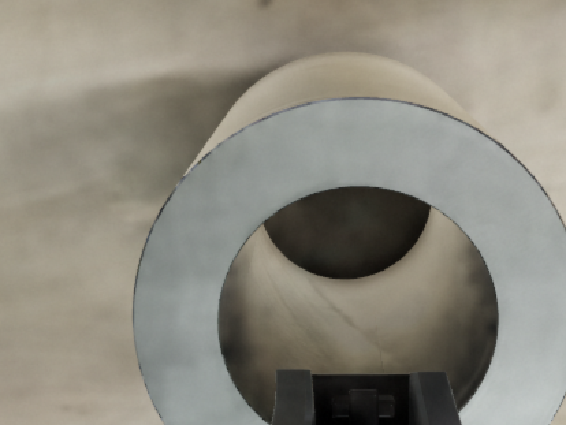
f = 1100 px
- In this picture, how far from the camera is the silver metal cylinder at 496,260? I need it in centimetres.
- 24.2 cm
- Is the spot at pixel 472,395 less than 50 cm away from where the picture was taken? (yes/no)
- Yes
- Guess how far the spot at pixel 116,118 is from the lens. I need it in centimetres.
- 39.3 cm
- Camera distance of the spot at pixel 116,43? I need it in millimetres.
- 388 mm
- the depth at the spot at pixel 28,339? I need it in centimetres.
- 41.1 cm
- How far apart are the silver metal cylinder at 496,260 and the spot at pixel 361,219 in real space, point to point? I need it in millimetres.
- 157 mm
